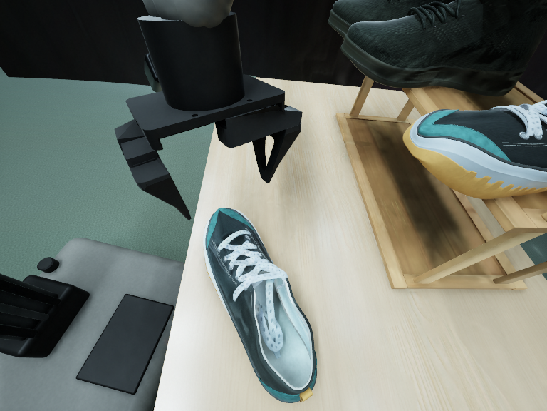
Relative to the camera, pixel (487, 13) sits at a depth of 10.1 in.
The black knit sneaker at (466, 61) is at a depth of 11.6 in.
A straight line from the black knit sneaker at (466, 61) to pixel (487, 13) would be 2.0 in long.
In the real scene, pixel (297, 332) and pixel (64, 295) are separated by 24.7 in, point to point.
